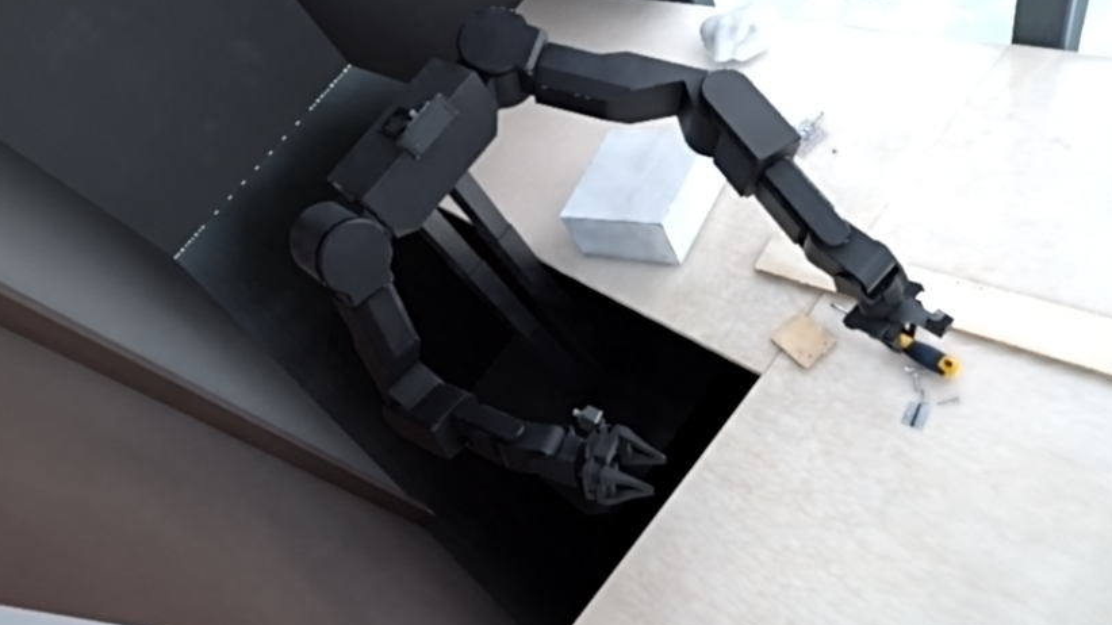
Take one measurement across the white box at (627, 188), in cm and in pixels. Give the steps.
Real size ≈ 25.1 cm
Edges: (587, 167), (699, 227)
Size in pixels = sqrt((699 - 587)^2 + (227 - 167)^2) = 127 px
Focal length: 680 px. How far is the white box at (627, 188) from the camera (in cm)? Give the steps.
Distance from the camera = focal length * real size / size in pixels = 680 * 25.1 / 127 = 134.4 cm
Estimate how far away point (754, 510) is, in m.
1.03
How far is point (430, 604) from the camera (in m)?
1.48
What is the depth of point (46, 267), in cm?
160.3
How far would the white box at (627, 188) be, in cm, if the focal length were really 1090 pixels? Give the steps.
Distance from the camera = focal length * real size / size in pixels = 1090 * 25.1 / 127 = 215.4 cm
